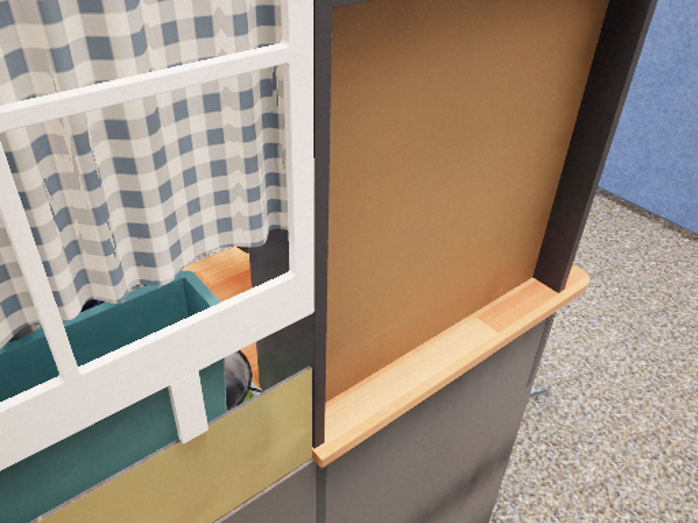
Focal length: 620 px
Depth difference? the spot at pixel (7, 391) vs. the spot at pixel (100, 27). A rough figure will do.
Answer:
about 0.10 m
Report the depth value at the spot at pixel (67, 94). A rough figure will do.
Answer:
about 0.24 m
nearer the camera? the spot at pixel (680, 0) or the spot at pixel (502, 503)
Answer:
the spot at pixel (502, 503)
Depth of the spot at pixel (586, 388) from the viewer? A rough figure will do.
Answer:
about 1.26 m
